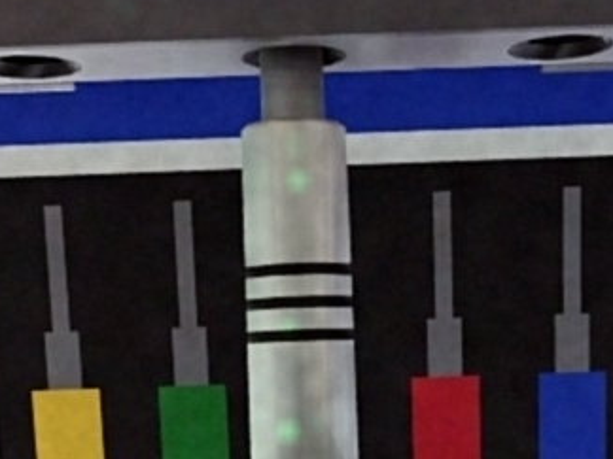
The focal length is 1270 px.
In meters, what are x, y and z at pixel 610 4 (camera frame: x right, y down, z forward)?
(0.037, -0.027, 0.154)

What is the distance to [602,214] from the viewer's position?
0.333m

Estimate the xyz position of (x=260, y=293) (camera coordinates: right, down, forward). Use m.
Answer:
(-0.006, 0.008, 0.155)

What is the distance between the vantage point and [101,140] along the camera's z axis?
13.04 inches

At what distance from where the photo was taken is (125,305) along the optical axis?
1.108 feet

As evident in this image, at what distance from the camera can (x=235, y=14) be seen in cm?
15.4

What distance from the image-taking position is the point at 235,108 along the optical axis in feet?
1.082

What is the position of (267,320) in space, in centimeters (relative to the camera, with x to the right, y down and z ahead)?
(-0.5, 1.1, 15.4)

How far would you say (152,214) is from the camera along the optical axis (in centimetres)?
33.4

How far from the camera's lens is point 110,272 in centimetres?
33.6

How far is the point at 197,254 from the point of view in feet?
1.101

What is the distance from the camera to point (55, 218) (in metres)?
0.334
